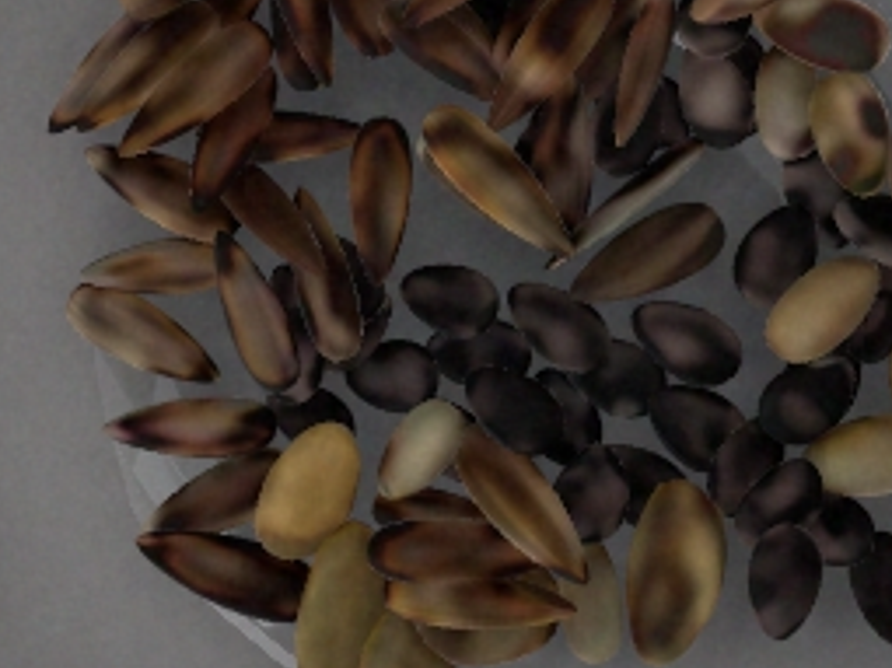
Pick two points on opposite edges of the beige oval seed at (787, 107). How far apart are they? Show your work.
True span: about 1.3 cm
Opposite edges: (787, 53), (787, 157)
Apparent span = 157 - 53 = 104 px
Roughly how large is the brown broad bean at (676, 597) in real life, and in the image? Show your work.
True span: about 2.4 cm
Opposite edges: (676, 480), (676, 661)
Apparent span = 661 - 480 = 181 px
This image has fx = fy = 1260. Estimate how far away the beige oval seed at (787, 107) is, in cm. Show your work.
Depth = focal length * true span / apparent span = 1260 * 1.3 / 104 = 15.8 cm
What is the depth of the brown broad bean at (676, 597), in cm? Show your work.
Depth = focal length * true span / apparent span = 1260 * 2.4 / 181 = 16.7 cm
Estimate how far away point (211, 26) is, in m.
0.17
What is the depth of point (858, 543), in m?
0.16
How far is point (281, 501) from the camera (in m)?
0.17
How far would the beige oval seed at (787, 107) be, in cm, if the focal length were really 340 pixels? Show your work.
Depth = focal length * true span / apparent span = 340 * 1.3 / 104 = 4.2 cm
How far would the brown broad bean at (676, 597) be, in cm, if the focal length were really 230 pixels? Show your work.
Depth = focal length * true span / apparent span = 230 * 2.4 / 181 = 3.0 cm
